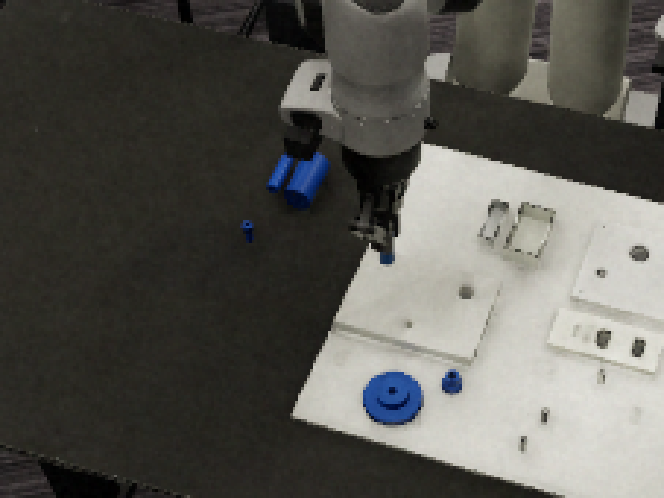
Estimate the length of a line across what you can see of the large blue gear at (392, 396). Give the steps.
Real size ≈ 6.0 cm
Edge pixels: (363, 396), (423, 396)
Apparent size = 423 − 363 = 60 px
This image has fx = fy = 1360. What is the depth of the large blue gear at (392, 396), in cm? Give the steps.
Distance from the camera = focal length × real size ÷ apparent size = 1360 × 6.0 ÷ 60 = 136.0 cm
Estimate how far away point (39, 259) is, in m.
1.467
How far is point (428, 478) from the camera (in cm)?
132.9
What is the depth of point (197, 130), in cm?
156.3
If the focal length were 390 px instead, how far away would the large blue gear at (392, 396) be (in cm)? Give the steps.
Distance from the camera = focal length × real size ÷ apparent size = 390 × 6.0 ÷ 60 = 39.0 cm
